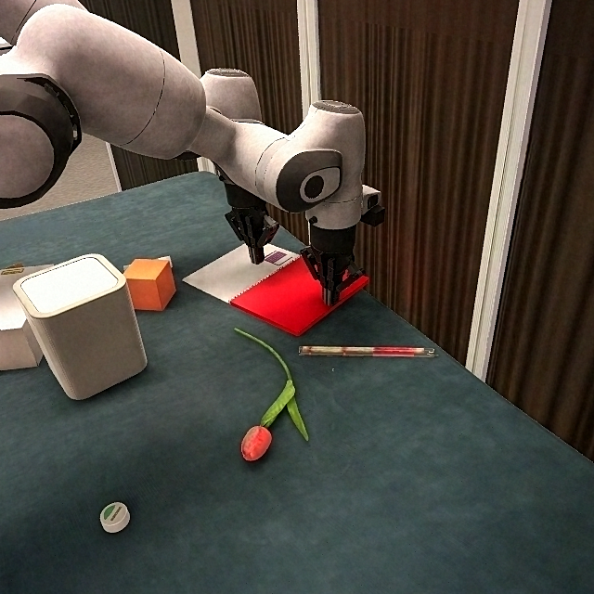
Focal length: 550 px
the white cylinder at (111, 517) camera range:
25.3 inches.
distance the pink tulip at (254, 448) to the white bin at (69, 316):
12.3 inches.
dist the surface at (177, 491) to the white cylinder at (111, 517):
3.2 inches.
the white bin at (69, 316) depth (from camera):
29.6 inches.
